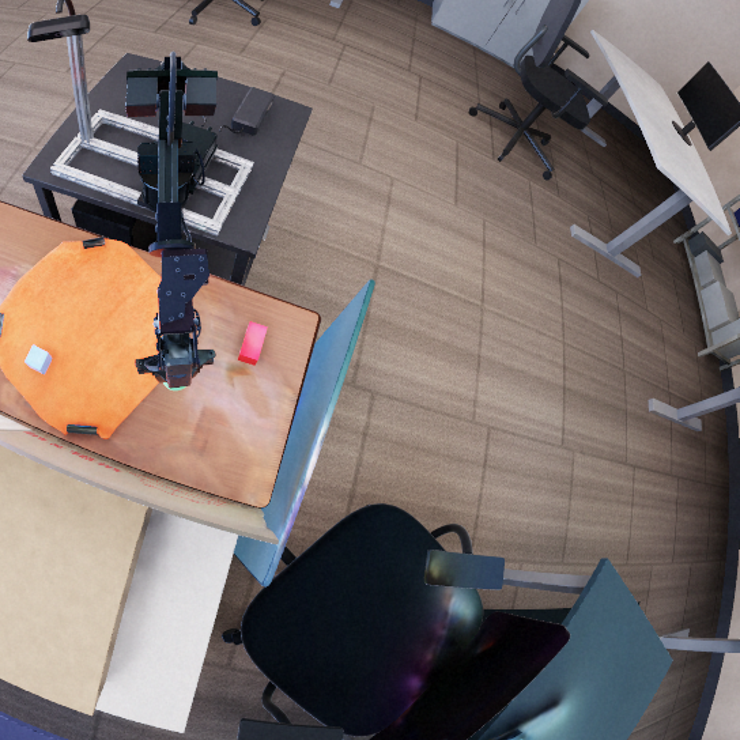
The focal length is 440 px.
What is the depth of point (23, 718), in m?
0.74
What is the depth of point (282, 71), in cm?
205.3
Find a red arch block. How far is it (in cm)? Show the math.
Location: (250, 338)
Endpoints: (246, 363), (259, 323)
Apparent size = √((259 − 246)² + (363 − 323)²) = 42 px
True size ≈ 6.4 cm
Depth = focal length × true size ÷ apparent size = 440 × 6.4 ÷ 42 = 67.0 cm
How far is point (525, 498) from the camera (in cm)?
147.2
